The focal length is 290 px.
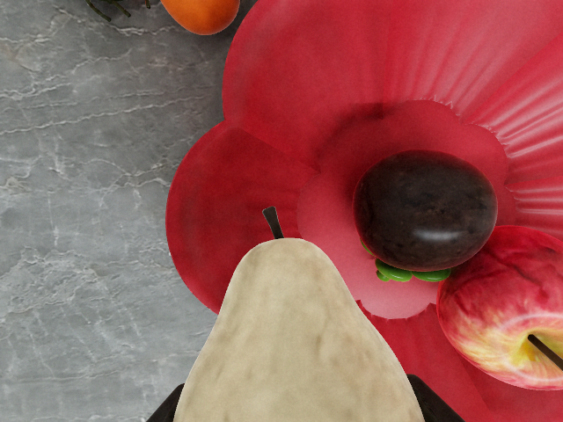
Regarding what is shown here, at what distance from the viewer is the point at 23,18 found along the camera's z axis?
0.15 metres

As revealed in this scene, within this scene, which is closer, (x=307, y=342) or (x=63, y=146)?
(x=307, y=342)

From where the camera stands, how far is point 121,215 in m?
0.17

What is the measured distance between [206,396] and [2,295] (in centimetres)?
19.8

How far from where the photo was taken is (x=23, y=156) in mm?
165

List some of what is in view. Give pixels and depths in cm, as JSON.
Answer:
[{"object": "dark purple mangosteen", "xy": [425, 190], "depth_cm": 11.3}]

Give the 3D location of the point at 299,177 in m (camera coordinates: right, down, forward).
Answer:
(0.010, -0.019, 0.163)

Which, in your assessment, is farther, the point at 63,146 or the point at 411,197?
the point at 63,146

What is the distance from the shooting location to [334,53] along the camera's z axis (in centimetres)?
13.5

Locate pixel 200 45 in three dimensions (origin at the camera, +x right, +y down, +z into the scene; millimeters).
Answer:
(-45, -91, 158)

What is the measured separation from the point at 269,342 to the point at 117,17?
0.598ft

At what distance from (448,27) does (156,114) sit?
0.16m

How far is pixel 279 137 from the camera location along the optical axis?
142mm

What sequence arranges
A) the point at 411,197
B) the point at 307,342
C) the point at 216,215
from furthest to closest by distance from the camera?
the point at 216,215, the point at 411,197, the point at 307,342

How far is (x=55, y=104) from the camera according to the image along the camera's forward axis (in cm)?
16.1

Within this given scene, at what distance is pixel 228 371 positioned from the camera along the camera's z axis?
64 mm

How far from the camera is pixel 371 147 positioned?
167 millimetres

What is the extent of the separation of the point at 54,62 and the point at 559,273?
0.26 meters
